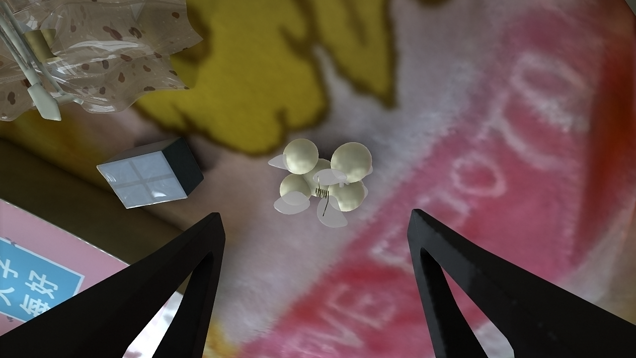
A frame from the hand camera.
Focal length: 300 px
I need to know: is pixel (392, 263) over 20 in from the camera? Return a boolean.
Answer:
false
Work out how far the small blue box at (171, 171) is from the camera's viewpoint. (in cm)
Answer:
approximately 15.2 cm
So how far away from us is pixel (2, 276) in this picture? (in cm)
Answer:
approximately 22.9 cm
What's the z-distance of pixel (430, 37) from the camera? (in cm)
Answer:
approximately 14.6 cm
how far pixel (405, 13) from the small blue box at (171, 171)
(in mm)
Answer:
approximately 139 mm
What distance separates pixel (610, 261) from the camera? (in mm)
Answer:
approximately 178 mm
